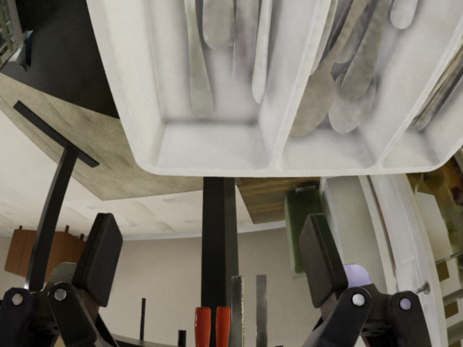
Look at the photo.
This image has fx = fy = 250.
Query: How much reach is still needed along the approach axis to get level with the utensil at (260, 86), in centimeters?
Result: 6.6cm.
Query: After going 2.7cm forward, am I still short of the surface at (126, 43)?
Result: Yep.
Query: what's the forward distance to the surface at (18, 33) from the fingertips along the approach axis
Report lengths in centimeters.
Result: 5.6cm.
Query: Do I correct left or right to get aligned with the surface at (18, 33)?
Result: Left.
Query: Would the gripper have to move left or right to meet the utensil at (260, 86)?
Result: Right.
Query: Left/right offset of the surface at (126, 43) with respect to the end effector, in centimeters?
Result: Left 4.2cm.
